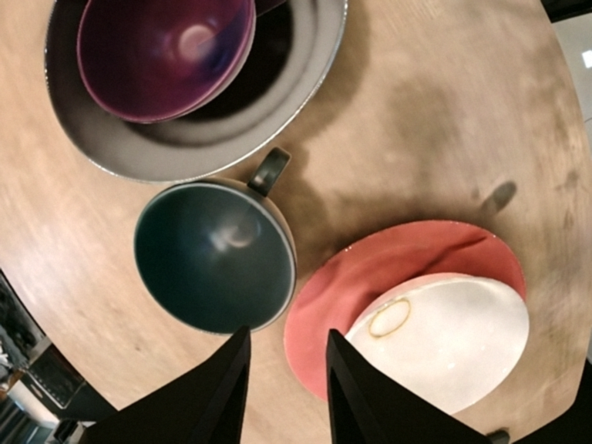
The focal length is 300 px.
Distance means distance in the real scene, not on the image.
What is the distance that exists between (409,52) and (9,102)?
393 mm

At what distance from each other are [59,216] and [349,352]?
30.6 cm

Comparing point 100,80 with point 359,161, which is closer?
point 100,80

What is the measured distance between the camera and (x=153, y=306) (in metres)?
0.262

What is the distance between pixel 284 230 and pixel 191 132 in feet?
0.296

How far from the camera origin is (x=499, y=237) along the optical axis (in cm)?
20.8

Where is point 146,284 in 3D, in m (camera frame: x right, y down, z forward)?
(-0.094, 0.039, 0.168)

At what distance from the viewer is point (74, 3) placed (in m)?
0.113

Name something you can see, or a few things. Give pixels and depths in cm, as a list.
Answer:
- dark teal cup (209, 225): 21.8 cm

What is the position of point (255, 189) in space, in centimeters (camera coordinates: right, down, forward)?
(-2.2, -1.8, 15.9)

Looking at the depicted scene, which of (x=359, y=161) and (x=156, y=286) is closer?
(x=156, y=286)

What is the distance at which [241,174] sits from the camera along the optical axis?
0.210 meters

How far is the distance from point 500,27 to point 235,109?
20.7 centimetres

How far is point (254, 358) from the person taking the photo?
0.895ft

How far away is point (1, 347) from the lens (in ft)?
2.892

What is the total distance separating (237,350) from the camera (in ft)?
0.266

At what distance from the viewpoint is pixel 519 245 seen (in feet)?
0.685

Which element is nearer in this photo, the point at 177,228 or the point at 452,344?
the point at 177,228
